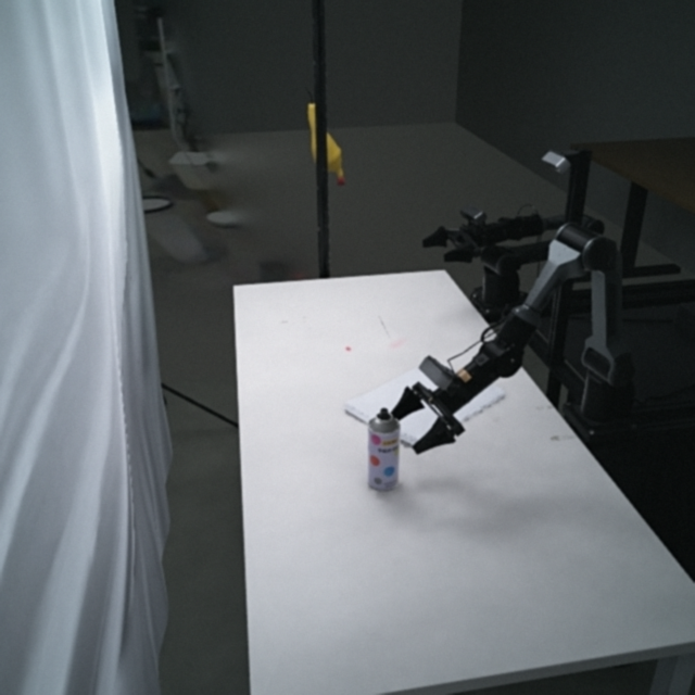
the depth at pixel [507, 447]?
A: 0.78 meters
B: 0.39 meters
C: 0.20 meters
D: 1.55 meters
D
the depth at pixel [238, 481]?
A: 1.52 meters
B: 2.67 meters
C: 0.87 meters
B
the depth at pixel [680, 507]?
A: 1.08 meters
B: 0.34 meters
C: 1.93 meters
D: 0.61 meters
C
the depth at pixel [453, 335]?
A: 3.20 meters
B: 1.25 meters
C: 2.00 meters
C
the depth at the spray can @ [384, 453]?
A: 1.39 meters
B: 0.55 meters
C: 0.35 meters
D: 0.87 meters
A
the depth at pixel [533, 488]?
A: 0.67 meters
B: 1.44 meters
B
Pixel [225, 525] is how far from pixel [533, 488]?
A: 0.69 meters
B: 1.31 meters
B
